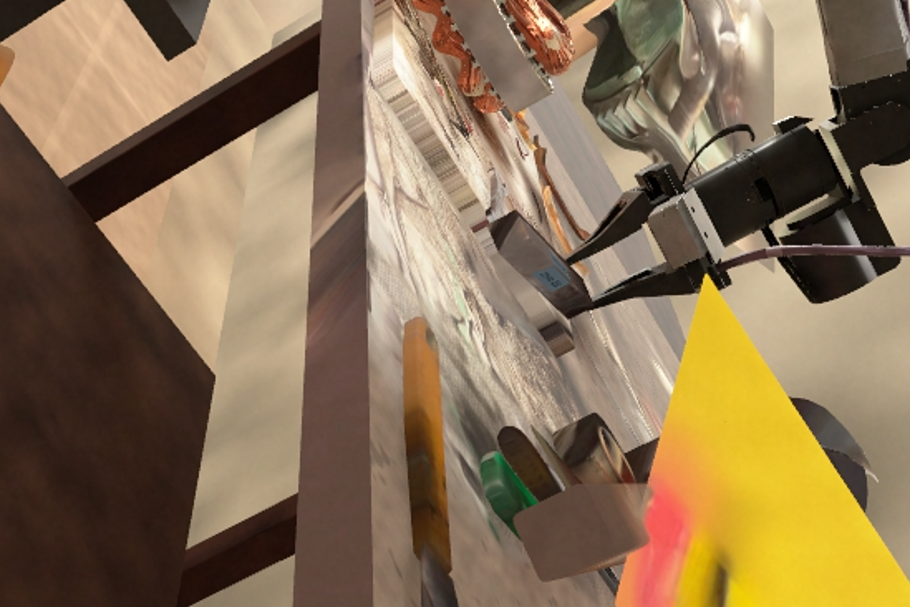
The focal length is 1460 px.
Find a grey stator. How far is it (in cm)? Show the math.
Location: (531, 47)
Opposite edges: (438, 50), (574, 50)
Size in the image = 574 − 438 = 136 px
Physical size ≈ 9.4 cm
Distance from the camera = focal length × physical size / size in the image = 1460 × 9.4 / 136 = 100.9 cm
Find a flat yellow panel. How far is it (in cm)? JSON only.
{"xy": [766, 495], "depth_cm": 64.0}
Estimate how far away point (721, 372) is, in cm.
63.2
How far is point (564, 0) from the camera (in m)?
1.263
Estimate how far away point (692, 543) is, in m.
0.645
